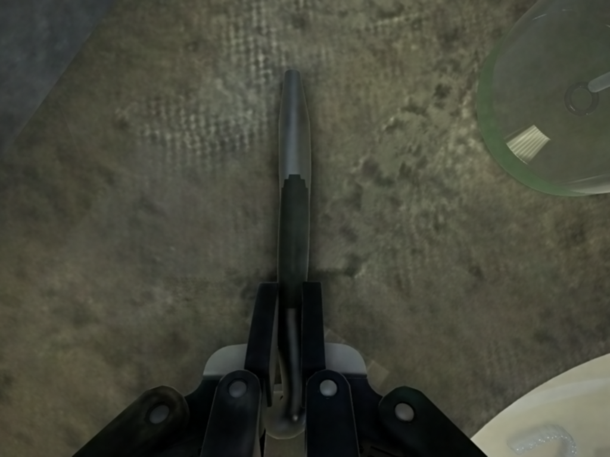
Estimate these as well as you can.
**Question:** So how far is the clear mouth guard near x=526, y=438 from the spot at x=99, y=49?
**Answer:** 37.4 cm.

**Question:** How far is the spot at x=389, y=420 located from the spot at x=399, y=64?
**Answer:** 13.1 cm.

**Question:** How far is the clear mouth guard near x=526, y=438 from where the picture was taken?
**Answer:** 26.3 cm.

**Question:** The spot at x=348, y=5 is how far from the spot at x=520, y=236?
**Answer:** 12.0 cm.

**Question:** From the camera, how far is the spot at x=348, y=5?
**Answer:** 14.1 cm.

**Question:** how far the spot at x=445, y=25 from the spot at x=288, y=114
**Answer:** 8.0 cm.

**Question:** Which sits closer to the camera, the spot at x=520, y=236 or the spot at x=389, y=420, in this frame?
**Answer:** The spot at x=389, y=420.

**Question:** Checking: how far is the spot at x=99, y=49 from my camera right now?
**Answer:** 14.1 cm.

